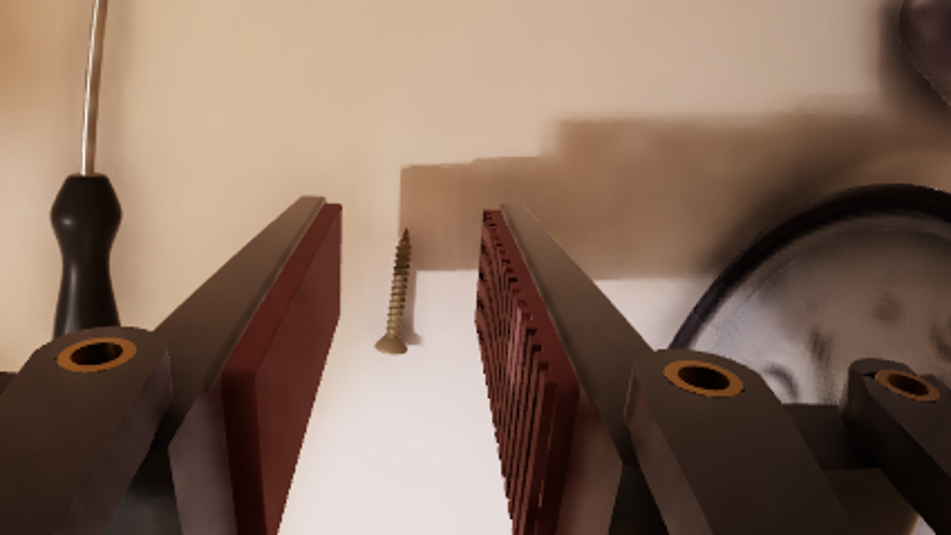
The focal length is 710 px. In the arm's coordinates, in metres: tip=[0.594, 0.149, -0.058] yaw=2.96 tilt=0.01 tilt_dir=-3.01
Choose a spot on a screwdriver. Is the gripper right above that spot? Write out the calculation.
Screwdriver: pixel (81, 245)
Spot straight below the gripper: (410, 228)
Offset right in the picture ≈ -0.068 m
Offset up in the picture ≈ -0.001 m
Picture right, in the arm's axes = (cos(yaw), sin(yaw)) = (cos(2.96), sin(2.96)) = (-0.984, 0.181)
Picture up, in the arm's axes = (-sin(yaw), cos(yaw)) = (-0.181, -0.984)
Move = offset right · picture right + offset up · picture up = -0.068 · (-0.984, 0.181) + (-0.001) · (-0.181, -0.984) = (0.067, -0.011) m
New position = tip + move = (0.594, 0.149) + (0.067, -0.011) = (0.661, 0.138) m
Length of the move = √(0.067² + (-0.011)²) = 0.068 m
Lined up (within 0.02 m)? 0.068 ≥ 0.02, so no
